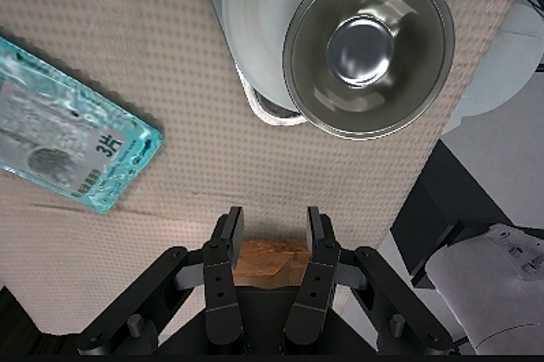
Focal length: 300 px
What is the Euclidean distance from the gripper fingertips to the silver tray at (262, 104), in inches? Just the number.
6.4
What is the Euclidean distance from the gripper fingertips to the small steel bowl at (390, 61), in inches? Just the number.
8.0
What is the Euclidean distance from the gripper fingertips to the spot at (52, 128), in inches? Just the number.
10.7
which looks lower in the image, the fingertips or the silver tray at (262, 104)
the fingertips
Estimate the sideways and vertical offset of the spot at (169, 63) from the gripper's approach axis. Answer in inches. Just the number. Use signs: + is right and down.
(-4.3, -3.2)
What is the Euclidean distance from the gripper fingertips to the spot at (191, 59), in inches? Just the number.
8.0
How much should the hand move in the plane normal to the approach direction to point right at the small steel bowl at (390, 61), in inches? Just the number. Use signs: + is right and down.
(4.2, -3.3)
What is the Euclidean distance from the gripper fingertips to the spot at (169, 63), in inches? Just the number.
8.3
